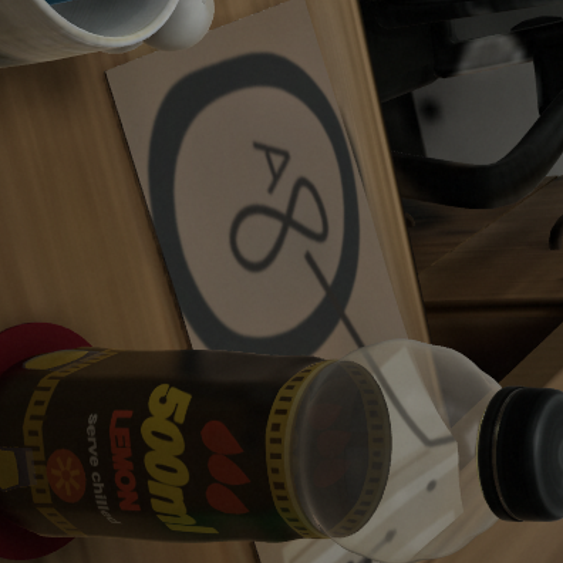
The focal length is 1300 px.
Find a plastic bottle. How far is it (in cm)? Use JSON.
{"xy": [330, 447], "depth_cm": 40.2}
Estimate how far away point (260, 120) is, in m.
0.657
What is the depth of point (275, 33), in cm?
67.2
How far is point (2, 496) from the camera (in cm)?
47.8
